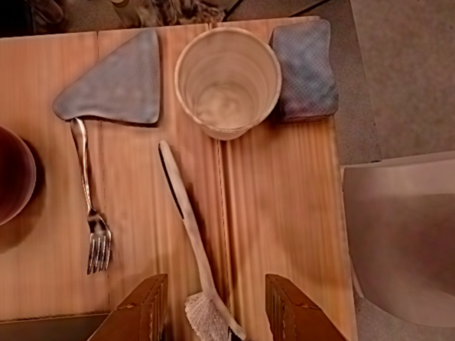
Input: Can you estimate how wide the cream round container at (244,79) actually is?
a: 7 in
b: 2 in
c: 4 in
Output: c
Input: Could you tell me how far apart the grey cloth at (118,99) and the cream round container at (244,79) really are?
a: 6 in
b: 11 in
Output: a
